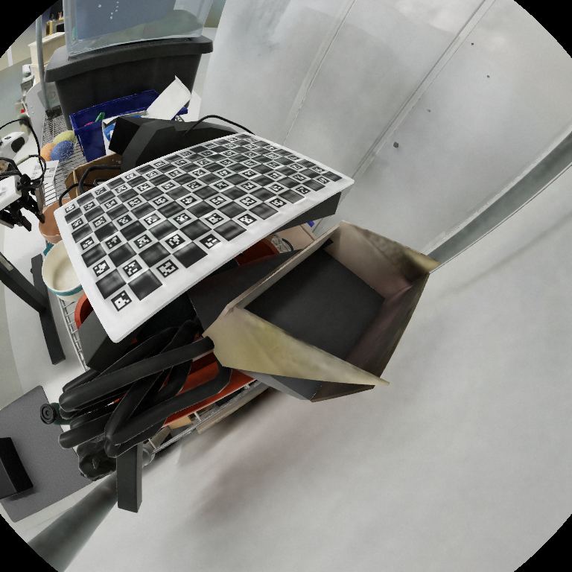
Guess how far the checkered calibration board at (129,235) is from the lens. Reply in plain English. 17 cm from the camera.
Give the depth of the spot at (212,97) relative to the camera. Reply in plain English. Depth: 137 cm.
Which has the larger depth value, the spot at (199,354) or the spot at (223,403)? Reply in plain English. the spot at (223,403)
